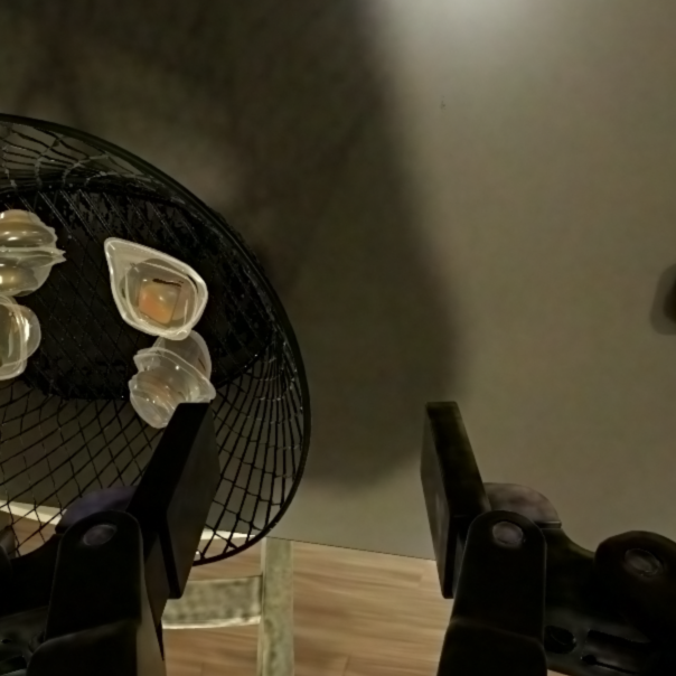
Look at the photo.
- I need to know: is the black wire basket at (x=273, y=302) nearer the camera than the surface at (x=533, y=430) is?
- Yep.
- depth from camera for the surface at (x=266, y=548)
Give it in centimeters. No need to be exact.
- 52 centimeters.
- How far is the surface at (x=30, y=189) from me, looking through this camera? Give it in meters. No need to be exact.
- 0.25 meters.
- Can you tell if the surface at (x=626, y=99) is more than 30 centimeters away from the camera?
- Nope.
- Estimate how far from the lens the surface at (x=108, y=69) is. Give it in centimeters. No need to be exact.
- 24 centimeters.
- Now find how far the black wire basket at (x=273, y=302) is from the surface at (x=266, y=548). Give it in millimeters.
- 421 millimeters.
